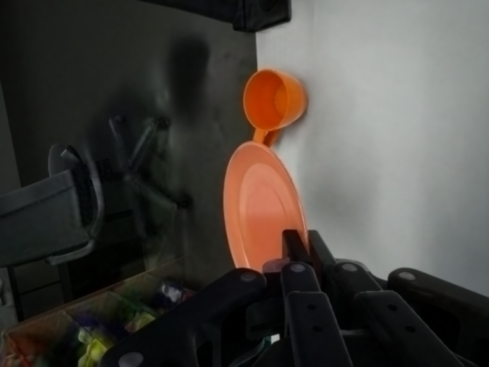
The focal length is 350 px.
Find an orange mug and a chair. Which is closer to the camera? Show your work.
Orange mug: at (271, 89), depth ≈ 35.0 cm
Chair: at (65, 204), depth ≈ 146.0 cm
Depths: 35.0 < 146.0
Answer: orange mug
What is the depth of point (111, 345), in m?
1.213
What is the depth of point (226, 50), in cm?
141.9
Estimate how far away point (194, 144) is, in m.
1.681
